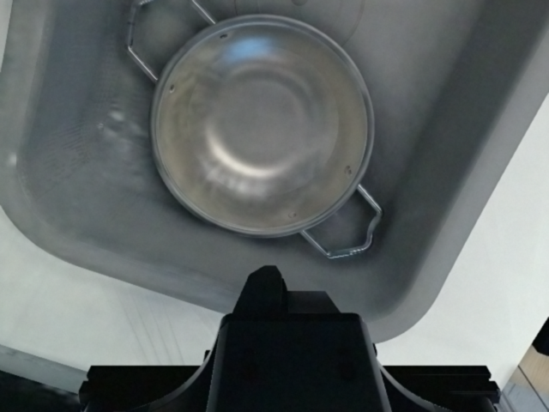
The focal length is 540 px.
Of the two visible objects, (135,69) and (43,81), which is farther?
(135,69)

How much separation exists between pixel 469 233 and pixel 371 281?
0.052 m

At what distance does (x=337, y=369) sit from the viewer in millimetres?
86

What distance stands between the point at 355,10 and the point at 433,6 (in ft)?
0.114

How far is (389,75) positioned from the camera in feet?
0.835

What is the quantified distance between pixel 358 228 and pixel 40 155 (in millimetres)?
150

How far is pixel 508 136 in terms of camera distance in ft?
0.631

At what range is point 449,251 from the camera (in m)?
0.208

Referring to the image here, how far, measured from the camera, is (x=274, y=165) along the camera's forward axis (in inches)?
10.56

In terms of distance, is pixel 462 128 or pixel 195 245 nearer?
pixel 462 128

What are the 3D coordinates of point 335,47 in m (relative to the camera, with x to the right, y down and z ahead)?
(0.025, -0.065, 0.223)

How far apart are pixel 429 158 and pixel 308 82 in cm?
6.6

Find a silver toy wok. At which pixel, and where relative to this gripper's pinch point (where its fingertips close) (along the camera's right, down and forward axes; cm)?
(274,102), offset (-0.4, -8.0, 8.5)

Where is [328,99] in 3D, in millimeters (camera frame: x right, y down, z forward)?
(25, -49, 253)

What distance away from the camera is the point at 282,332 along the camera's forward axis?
96 millimetres

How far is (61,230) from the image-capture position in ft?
0.683

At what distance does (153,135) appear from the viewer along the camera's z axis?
23.6cm
